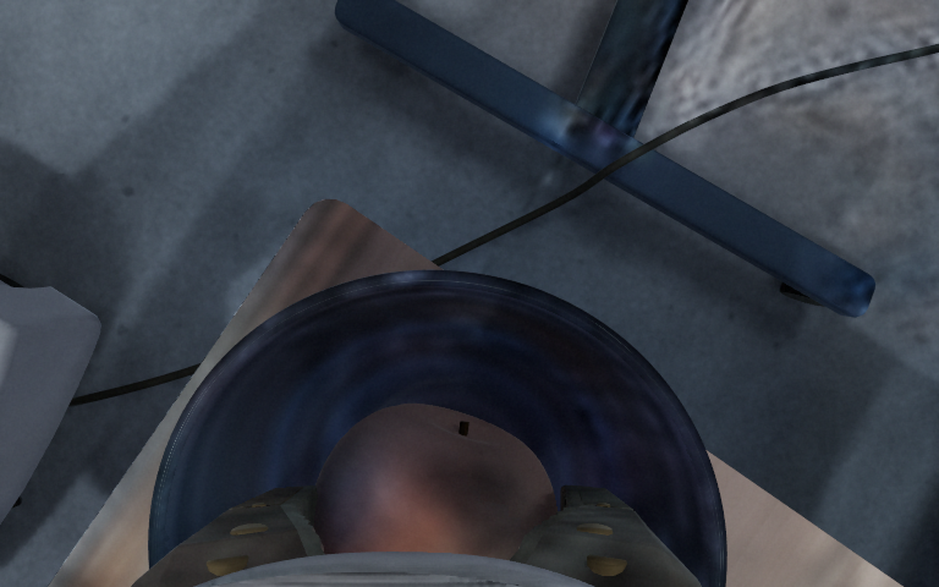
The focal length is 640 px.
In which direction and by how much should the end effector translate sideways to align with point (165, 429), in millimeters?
left by 103 millimeters
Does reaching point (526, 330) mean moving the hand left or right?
right
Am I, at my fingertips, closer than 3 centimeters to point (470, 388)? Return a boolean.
false
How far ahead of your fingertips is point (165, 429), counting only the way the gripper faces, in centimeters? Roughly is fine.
approximately 5 centimeters
